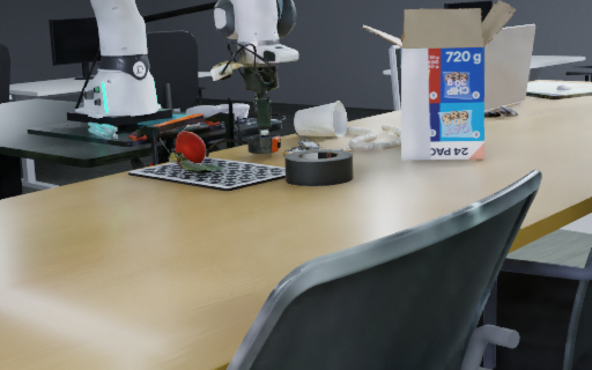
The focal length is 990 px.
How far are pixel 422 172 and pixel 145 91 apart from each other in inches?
31.43

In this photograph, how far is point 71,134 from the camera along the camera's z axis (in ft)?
7.751

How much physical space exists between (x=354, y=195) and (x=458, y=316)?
0.596 metres

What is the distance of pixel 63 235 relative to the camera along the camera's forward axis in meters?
1.497

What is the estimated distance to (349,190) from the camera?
174.0 cm

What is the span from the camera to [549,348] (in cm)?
170.8

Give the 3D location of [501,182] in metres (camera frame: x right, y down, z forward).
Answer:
(0.364, -0.005, 1.757)

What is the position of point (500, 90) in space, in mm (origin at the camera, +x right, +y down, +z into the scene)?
(554, -256, 2689)

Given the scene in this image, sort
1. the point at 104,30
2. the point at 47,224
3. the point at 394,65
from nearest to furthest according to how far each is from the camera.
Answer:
the point at 47,224, the point at 104,30, the point at 394,65

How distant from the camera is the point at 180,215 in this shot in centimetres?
159.6

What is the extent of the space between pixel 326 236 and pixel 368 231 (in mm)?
64

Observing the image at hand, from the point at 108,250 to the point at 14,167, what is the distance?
1643 mm

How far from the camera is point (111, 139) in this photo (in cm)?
226.4

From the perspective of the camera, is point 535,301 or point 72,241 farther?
point 535,301

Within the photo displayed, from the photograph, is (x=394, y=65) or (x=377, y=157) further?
(x=394, y=65)

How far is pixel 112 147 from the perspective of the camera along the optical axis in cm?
222.4

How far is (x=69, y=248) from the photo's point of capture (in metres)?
1.419
